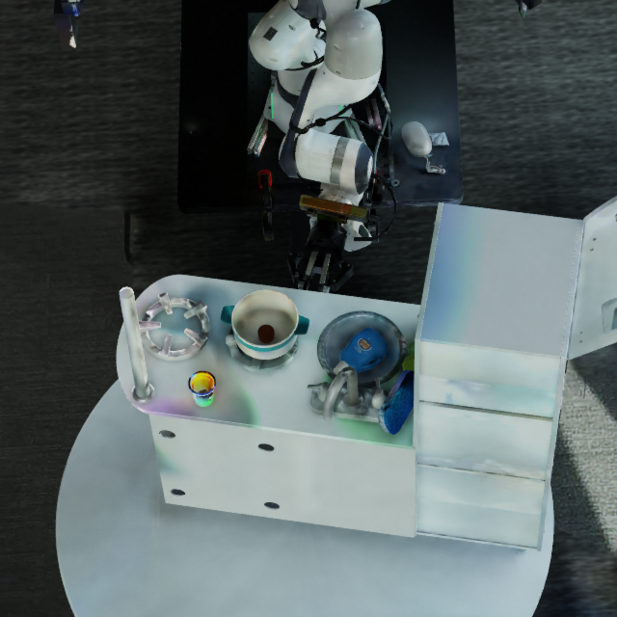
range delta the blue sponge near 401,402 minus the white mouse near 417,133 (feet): -2.3
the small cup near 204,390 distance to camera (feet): 14.1
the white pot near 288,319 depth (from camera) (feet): 14.3
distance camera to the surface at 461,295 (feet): 13.0
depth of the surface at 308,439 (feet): 14.0
